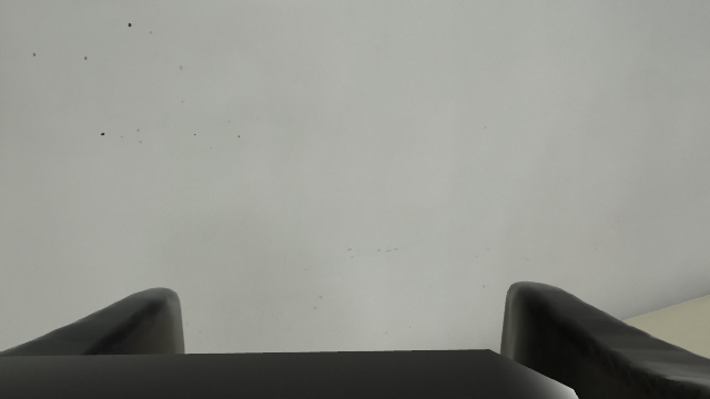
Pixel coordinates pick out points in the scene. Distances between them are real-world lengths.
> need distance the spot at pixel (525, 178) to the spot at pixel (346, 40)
Roughly 8.5 in
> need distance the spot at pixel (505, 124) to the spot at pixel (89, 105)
Roughly 12.9 in
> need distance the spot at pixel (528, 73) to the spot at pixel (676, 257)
Roughly 11.8 in
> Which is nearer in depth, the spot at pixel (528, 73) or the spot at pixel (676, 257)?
The spot at pixel (528, 73)
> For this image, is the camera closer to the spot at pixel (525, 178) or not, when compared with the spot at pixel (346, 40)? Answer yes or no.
No
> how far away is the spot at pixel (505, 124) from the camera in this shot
Roughly 23.8 in
